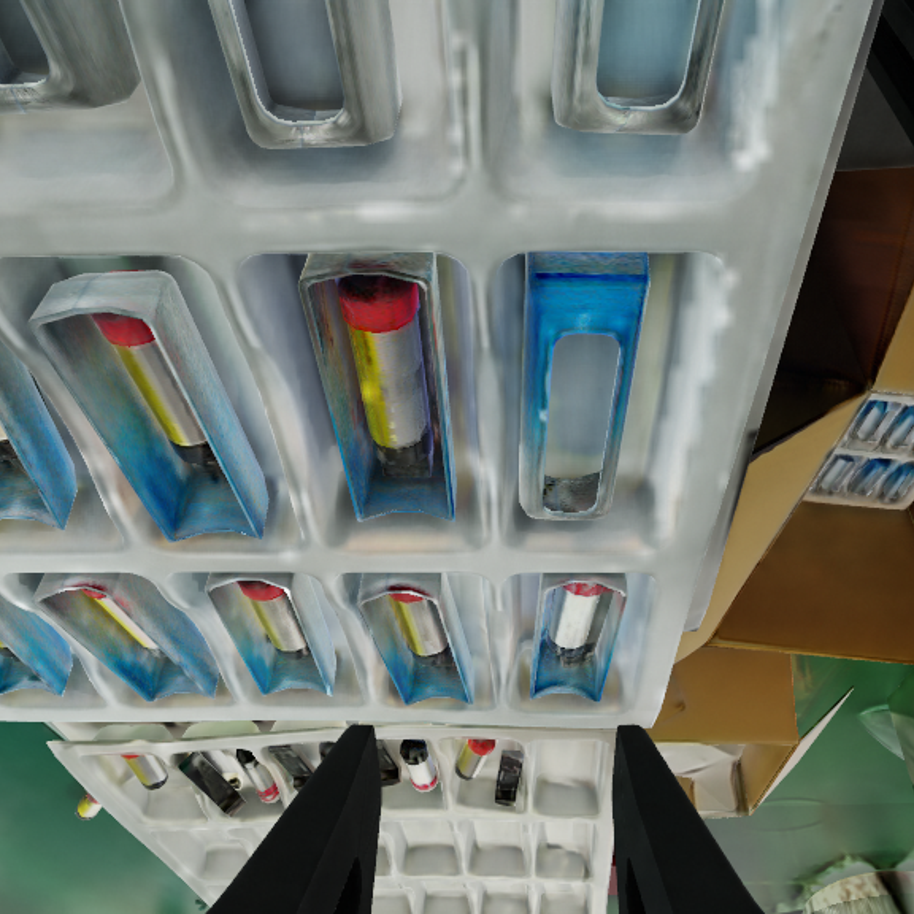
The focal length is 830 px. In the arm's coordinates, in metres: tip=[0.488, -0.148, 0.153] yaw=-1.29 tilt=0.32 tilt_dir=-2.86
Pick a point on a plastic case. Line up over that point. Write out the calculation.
Plastic case: at (622, 280)
Going straight down, the gripper lands at: (503, 288)
Gap right in the image ≈ 0.025 m
Gap up in the image ≈ 0.002 m
Image right, in the arm's axes = (cos(yaw), sin(yaw)) = (cos(-1.29), sin(-1.29)) = (0.277, -0.961)
Image up, in the arm's axes = (-sin(yaw), cos(yaw)) = (0.961, 0.277)
Move = gap right * image right + gap up * image up = 0.025 * (0.277, -0.961) + 0.002 * (0.961, 0.277) = (0.009, -0.023) m
New position = tip + move = (0.488, -0.148) + (0.009, -0.023) = (0.497, -0.171) m
Distance to move = sqrt(0.009^2 + (-0.023)^2) = 0.025 m
Lined up already (within 0.02 m)? 0.025 >= 0.02, so no
